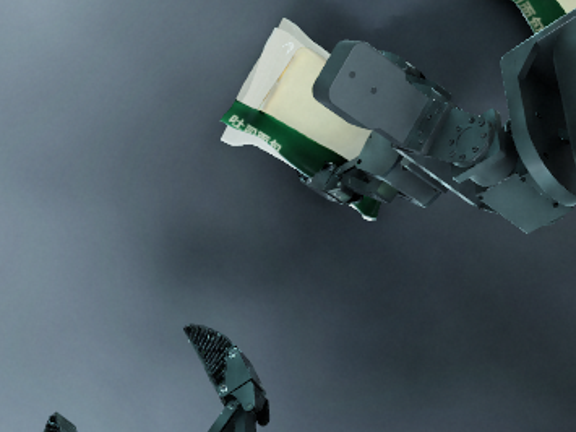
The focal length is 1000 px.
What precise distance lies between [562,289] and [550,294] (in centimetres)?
1.1

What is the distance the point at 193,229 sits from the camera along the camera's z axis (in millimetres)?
913

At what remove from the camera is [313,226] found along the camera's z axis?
2.977ft

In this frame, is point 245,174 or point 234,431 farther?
point 245,174

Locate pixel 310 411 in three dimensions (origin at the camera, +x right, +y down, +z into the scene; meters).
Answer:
(0.020, 0.176, 0.897)

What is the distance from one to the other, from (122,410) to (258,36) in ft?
1.19

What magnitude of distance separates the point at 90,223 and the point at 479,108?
0.37m

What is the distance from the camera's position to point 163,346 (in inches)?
35.73

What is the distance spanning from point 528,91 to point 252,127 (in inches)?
10.43

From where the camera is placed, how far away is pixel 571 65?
0.64 meters

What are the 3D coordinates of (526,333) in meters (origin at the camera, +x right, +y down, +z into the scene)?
(0.215, 0.106, 0.892)

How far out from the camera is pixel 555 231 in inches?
35.29

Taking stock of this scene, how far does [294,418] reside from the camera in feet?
2.94

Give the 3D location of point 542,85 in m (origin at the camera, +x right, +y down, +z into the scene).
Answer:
(0.179, -0.092, 0.694)

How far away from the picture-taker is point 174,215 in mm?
915

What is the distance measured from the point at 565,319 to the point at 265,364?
0.27m

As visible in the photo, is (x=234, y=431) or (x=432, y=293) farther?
(x=432, y=293)

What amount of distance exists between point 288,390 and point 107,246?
210mm

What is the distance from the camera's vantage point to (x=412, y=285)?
2.952 ft

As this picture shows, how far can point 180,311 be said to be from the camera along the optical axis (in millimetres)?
909
